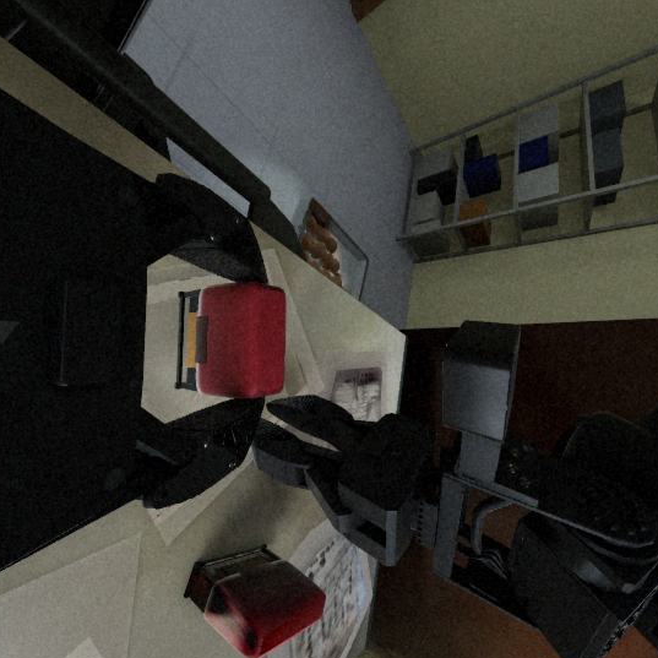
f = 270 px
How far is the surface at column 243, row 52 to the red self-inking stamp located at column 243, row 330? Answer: Roughly 173.7cm
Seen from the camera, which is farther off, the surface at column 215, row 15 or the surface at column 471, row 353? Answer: The surface at column 215, row 15
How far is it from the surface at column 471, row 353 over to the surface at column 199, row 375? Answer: Roughly 16.1cm
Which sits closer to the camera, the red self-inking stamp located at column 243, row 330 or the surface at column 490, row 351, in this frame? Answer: The surface at column 490, row 351
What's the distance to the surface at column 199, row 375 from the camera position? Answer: Roughly 18.6cm
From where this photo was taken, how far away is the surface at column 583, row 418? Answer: Roughly 18.4cm
